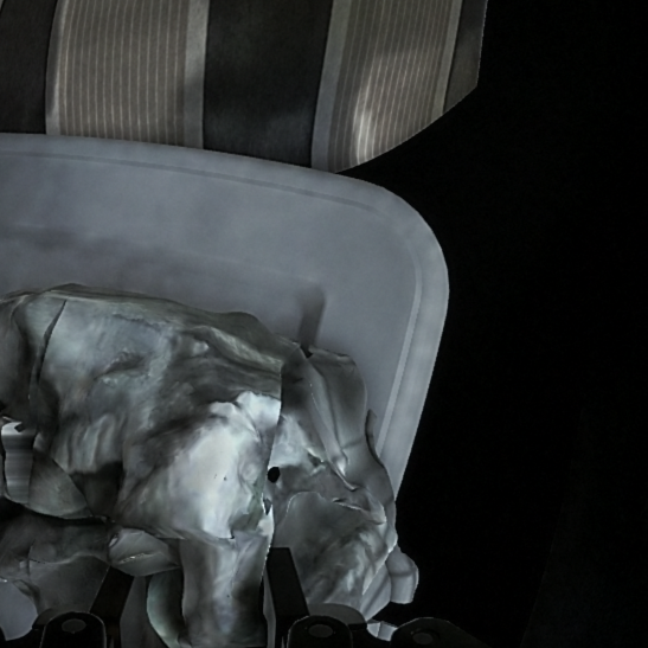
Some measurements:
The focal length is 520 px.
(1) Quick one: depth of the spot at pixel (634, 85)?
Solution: about 38.0 cm
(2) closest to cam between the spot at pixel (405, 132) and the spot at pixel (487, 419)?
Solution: the spot at pixel (405, 132)
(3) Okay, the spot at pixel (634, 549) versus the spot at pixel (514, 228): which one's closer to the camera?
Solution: the spot at pixel (634, 549)
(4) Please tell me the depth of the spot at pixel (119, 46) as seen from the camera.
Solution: about 24.1 cm
